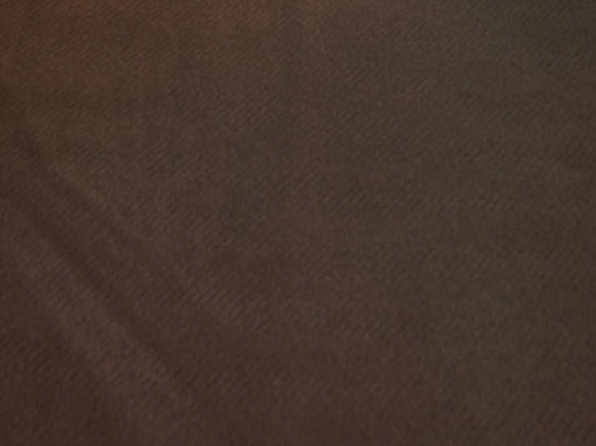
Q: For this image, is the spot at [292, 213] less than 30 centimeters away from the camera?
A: Yes.
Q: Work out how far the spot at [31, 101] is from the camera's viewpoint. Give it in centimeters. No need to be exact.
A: Approx. 15 centimeters.
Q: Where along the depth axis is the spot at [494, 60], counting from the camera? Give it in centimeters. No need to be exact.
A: Approx. 16 centimeters.
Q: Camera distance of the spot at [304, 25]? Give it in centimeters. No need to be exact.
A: Approx. 16 centimeters.
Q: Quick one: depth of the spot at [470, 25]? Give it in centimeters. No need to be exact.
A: Approx. 16 centimeters.
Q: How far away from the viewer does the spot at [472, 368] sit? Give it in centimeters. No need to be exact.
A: Approx. 13 centimeters.
